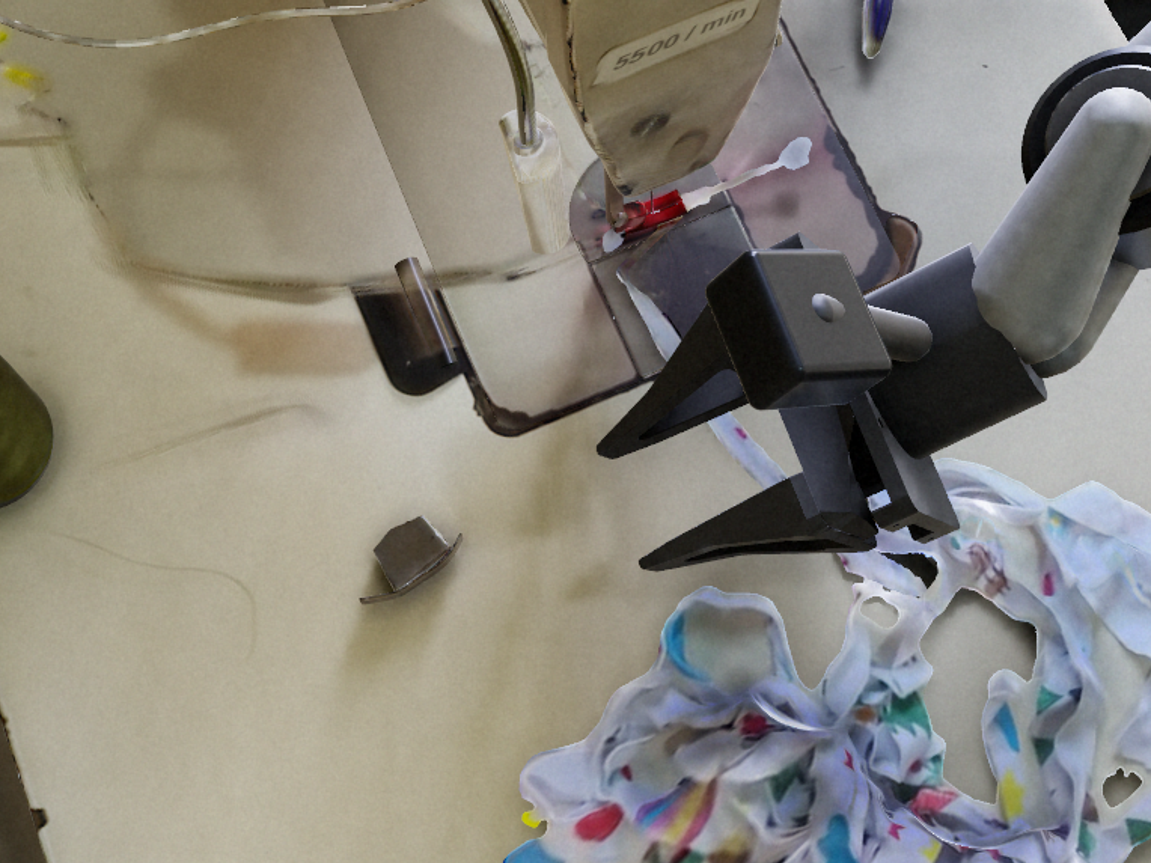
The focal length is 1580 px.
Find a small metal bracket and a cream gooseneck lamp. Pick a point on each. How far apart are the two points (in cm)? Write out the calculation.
Small metal bracket: at (421, 551), depth ≈ 62.1 cm
Cream gooseneck lamp: at (538, 172), depth ≈ 44.3 cm
Gap across the image ≈ 11.1 cm
Depth gap = 62.1 − 44.3 = 17.8 cm
Distance = √(gap across the image² + depth gap²) = √(11.1² + 17.8²) = 21.0 cm
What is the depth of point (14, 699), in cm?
63.2
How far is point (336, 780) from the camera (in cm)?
61.1
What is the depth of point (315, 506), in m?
0.638
